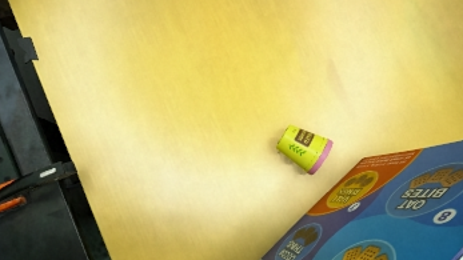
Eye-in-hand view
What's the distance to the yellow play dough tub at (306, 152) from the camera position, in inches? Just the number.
14.3
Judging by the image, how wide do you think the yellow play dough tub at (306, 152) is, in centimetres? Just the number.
5.0
